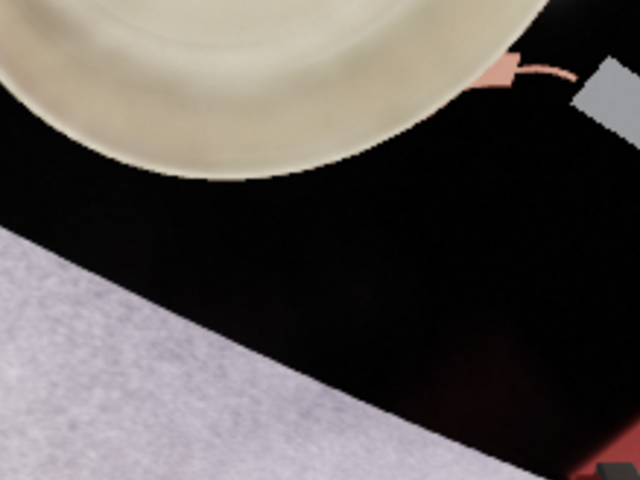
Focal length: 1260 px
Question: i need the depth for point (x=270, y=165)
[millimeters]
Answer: Its depth is about 391 millimeters.

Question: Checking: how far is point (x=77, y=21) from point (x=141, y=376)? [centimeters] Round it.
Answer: It's about 63 centimeters.

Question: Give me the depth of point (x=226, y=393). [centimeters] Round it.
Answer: I'd estimate 102 centimeters.

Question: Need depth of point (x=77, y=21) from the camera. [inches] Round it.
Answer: Somewhere near 15 inches.

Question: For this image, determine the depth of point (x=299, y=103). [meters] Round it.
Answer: Its depth is about 0.41 meters.

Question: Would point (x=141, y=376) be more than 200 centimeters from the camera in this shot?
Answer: No.

